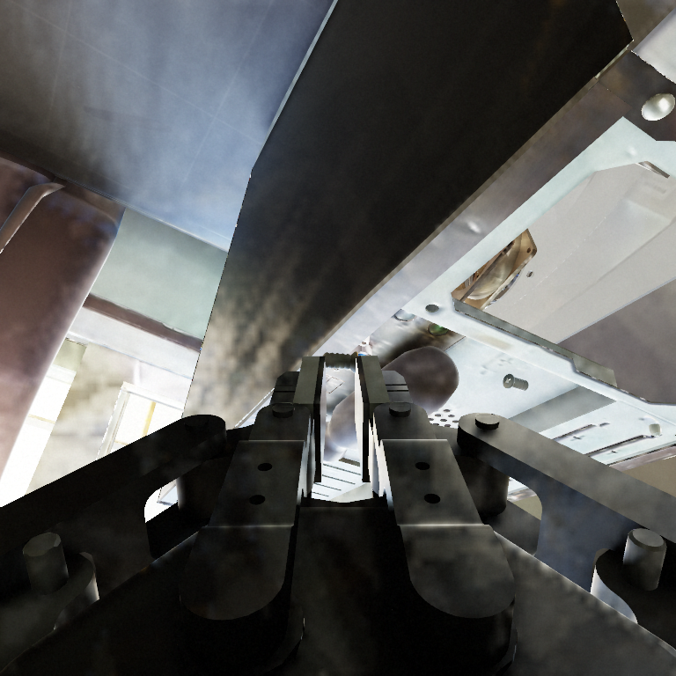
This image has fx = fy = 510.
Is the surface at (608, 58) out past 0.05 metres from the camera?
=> Yes.
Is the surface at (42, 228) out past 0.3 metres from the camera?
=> Yes.
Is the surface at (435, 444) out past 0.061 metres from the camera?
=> Yes.
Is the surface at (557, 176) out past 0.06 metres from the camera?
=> Yes.
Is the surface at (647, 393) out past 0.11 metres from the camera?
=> Yes.
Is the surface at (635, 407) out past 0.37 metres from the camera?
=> No.
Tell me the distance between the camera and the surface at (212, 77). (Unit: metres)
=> 0.600 metres.
